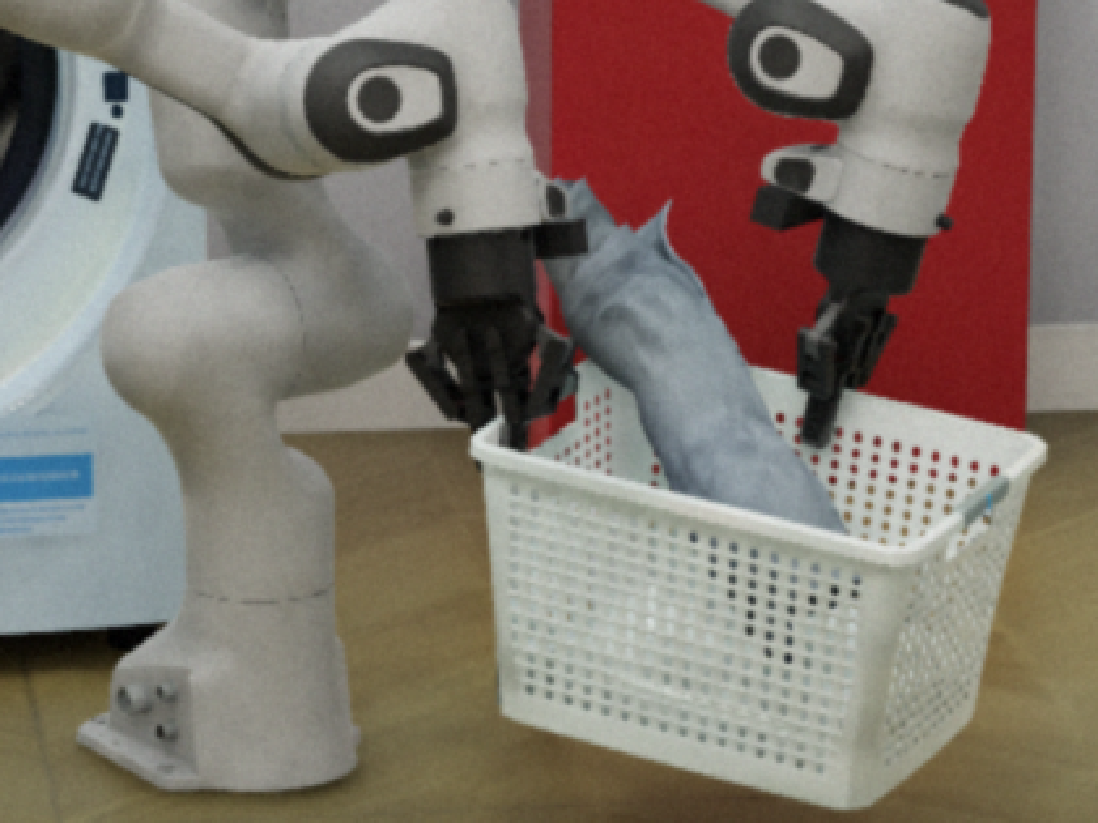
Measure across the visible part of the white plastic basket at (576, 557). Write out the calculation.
Physical size ≈ 36.5 cm
Edge pixels: (486, 510), (987, 635)
Size in the image = √((987 - 486)² + (635 - 510)²) = 516 px
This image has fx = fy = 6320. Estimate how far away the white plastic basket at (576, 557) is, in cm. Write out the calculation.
Depth = focal length × physical size / size in the image = 6320 × 36.5 / 516 = 447.1 cm
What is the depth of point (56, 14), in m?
4.261
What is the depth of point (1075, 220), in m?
5.711
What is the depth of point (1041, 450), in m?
4.432
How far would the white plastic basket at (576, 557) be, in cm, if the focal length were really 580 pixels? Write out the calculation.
Depth = focal length × physical size / size in the image = 580 × 36.5 / 516 = 41.0 cm
